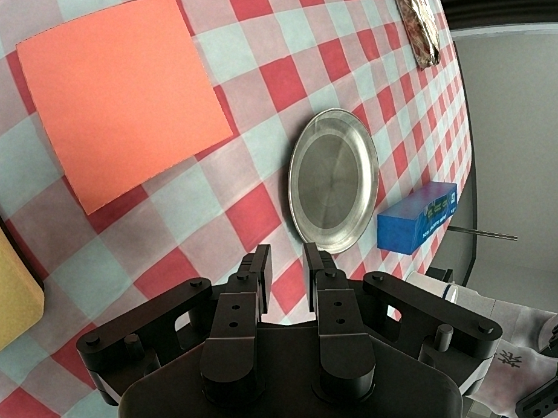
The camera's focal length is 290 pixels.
**How much distance separates the camera from the blue cracker box at (393,229)?**
About 329 mm.

**Along the viewing direction, how far away is the metal plate at (334,174)?**
About 276 mm.

**What's the distance to the shiny snack bag at (408,5) from the camera position?**
About 329 mm.

